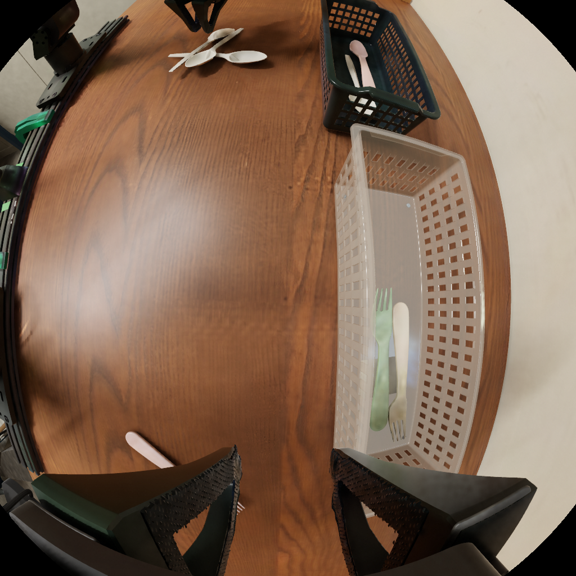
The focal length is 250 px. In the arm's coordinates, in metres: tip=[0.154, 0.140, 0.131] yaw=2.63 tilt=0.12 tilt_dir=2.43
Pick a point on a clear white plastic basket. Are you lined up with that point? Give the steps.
Clear white plastic basket: pixel (367, 235)
Going straight down, the gripper lands at: (269, 369)
Gap right in the image ≈ 0.060 m
Gap up in the image ≈ 0.110 m
Image right, in the arm's axes = (cos(yaw), sin(yaw)) = (cos(2.63), sin(2.63)) = (-0.872, 0.490)
Image up, in the arm's axes = (-sin(yaw), cos(yaw)) = (-0.490, -0.872)
Move = gap right * image right + gap up * image up = 0.060 * (-0.872, 0.490) + 0.110 * (-0.490, -0.872) = (-0.106, -0.067) m
New position = tip + move = (0.154, 0.140) + (-0.106, -0.067) = (0.048, 0.073) m
Length of the move = sqrt((-0.106)^2 + (-0.067)^2) = 0.125 m
Lined up (within 0.02 m)? 0.125 >= 0.02, so no
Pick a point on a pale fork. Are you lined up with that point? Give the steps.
Pale fork: pixel (398, 324)
Going straight down, the gripper lands at: (269, 369)
Gap right in the image ≈ 0.133 m
Gap up in the image ≈ 0.043 m
Image right, in the arm's axes = (cos(yaw), sin(yaw)) = (cos(2.63), sin(2.63)) = (-0.872, 0.490)
Image up, in the arm's axes = (-sin(yaw), cos(yaw)) = (-0.490, -0.872)
Move = gap right * image right + gap up * image up = 0.133 * (-0.872, 0.490) + 0.043 * (-0.490, -0.872) = (-0.137, 0.028) m
New position = tip + move = (0.154, 0.140) + (-0.137, 0.028) = (0.017, 0.168) m
Length of the move = sqrt((-0.137)^2 + 0.028^2) = 0.140 m
Lined up (within 0.02 m)? 0.140 >= 0.02, so no
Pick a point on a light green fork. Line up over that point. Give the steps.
Light green fork: pixel (383, 356)
Going straight down, the gripper lands at: (269, 369)
Gap right in the image ≈ 0.115 m
Gap up in the image ≈ 0.010 m
Image right, in the arm's axes = (cos(yaw), sin(yaw)) = (cos(2.63), sin(2.63)) = (-0.872, 0.490)
Image up, in the arm's axes = (-sin(yaw), cos(yaw)) = (-0.490, -0.872)
Move = gap right * image right + gap up * image up = 0.115 * (-0.872, 0.490) + 0.010 * (-0.490, -0.872) = (-0.105, 0.048) m
New position = tip + move = (0.154, 0.140) + (-0.105, 0.048) = (0.049, 0.188) m
Length of the move = sqrt((-0.105)^2 + 0.048^2) = 0.115 m
Lined up before moving (within 0.02 m)? 0.115 >= 0.02, so no
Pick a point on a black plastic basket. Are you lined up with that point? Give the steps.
Black plastic basket: pixel (341, 89)
Going straight down, the gripper lands at: (269, 369)
Gap right in the image ≈ 0.057 m
Gap up in the image ≈ 0.256 m
Image right, in the arm's axes = (cos(yaw), sin(yaw)) = (cos(2.63), sin(2.63)) = (-0.872, 0.490)
Image up, in the arm's axes = (-sin(yaw), cos(yaw)) = (-0.490, -0.872)
Move = gap right * image right + gap up * image up = 0.057 * (-0.872, 0.490) + 0.256 * (-0.490, -0.872) = (-0.175, -0.195) m
New position = tip + move = (0.154, 0.140) + (-0.175, -0.195) = (-0.021, -0.055) m
Length of the move = sqrt((-0.175)^2 + (-0.195)^2) = 0.262 m
Lined up (within 0.02 m)? 0.262 >= 0.02, so no
